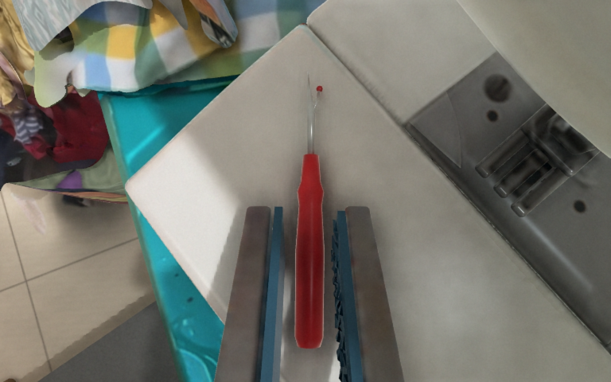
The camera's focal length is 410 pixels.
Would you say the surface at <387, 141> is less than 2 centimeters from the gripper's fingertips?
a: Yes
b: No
b
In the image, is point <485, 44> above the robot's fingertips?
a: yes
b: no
a
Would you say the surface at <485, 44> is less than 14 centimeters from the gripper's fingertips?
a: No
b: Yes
b
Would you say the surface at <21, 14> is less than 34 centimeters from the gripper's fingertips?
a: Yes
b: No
a
